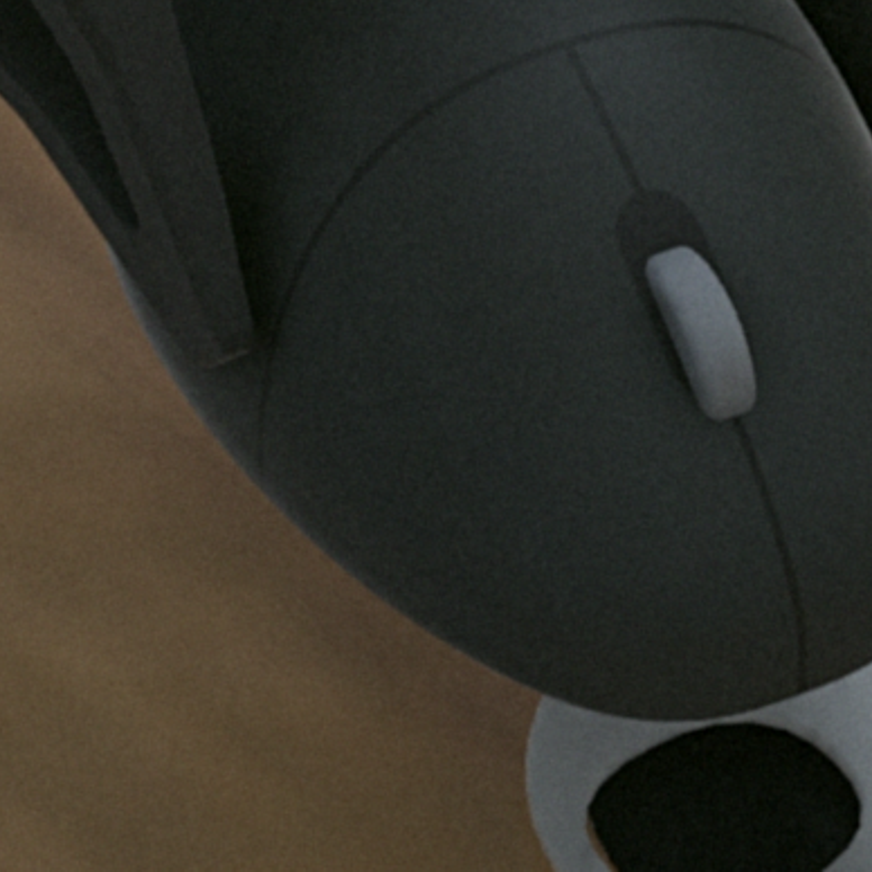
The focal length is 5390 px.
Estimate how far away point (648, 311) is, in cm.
52.4
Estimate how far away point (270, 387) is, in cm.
53.6
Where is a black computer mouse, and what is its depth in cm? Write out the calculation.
Pixel: (657, 448)
Edges: (213, 433), (858, 111)
Span in pixels = √((858 − 213)² + (433 − 111)²) = 721 px
Physical span ≈ 7.3 cm
Distance = focal length × physical span / span in pixels = 5390 × 7.3 / 721 = 54.6 cm
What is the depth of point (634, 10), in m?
0.54
